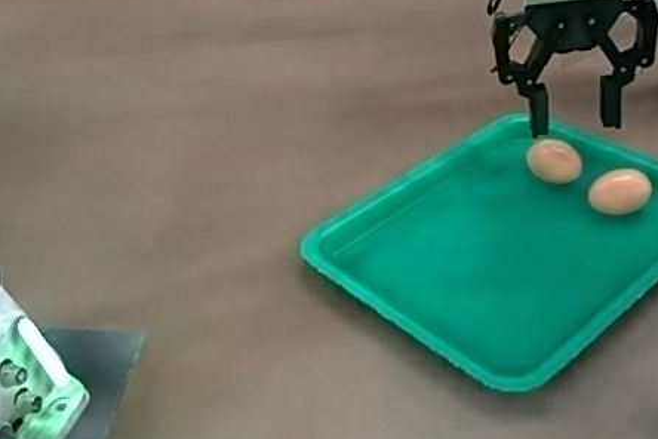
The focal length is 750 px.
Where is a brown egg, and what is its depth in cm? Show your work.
Position in the image: (612, 196)
Opposite edges: (588, 192), (650, 192)
Size in pixels = 650 − 588 = 62 px
True size ≈ 5.5 cm
Depth = focal length × true size ÷ size in pixels = 750 × 5.5 ÷ 62 = 66.5 cm
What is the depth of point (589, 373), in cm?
56.5
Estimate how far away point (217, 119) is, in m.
0.92
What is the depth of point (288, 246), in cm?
71.2
